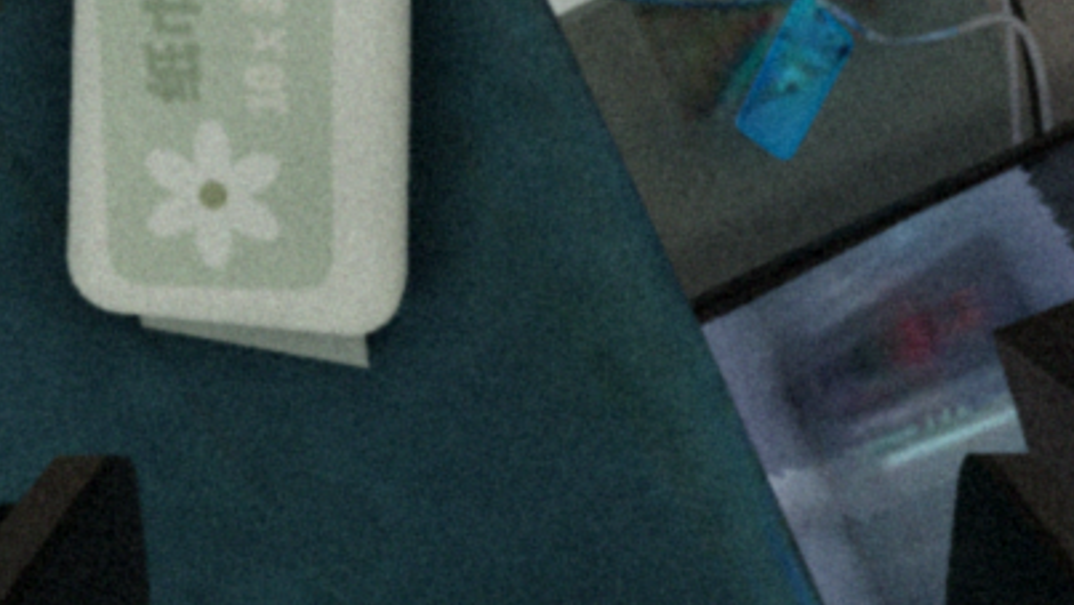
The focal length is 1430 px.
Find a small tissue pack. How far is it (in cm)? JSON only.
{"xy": [190, 233], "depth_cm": 24.4}
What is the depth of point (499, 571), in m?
0.29
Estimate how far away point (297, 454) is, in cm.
27.9
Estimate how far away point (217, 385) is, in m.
0.28
